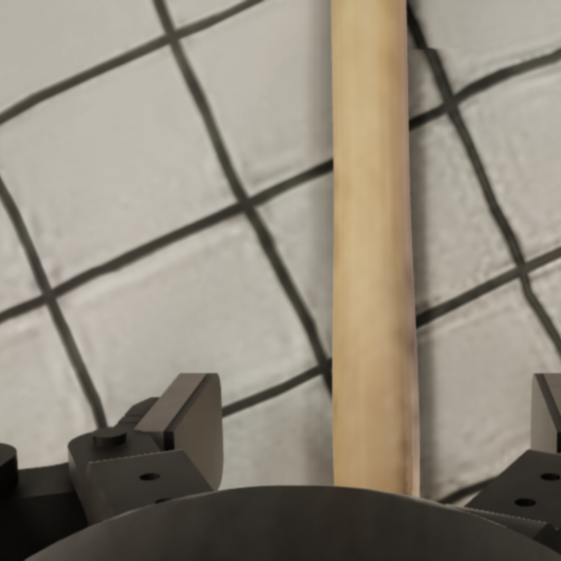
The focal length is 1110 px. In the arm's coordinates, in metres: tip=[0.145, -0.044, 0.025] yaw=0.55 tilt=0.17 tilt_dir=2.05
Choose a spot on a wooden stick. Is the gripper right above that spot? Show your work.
Wooden stick: pixel (392, 415)
Going straight down, the gripper lands at: (378, 415)
Error right in the image ≈ 0.002 m
Error up in the image ≈ 0.000 m
Image right, in the arm's axes = (cos(yaw), sin(yaw)) = (cos(0.55), sin(0.55)) = (0.853, 0.523)
Image up, in the arm's axes = (-sin(yaw), cos(yaw)) = (-0.523, 0.853)
Move = error right · image right + error up · image up = 0.002 · (0.853, 0.523) + 0.000 · (-0.523, 0.853) = (0.002, 0.001) m
Goal = tip + move = (0.145, -0.044) + (0.002, 0.001) = (0.147, -0.043) m
Distance to move = √(0.002² + 0.001²) = 0.002 m
Lined up (within 0.02 m)? 0.002 < 0.02, so yes
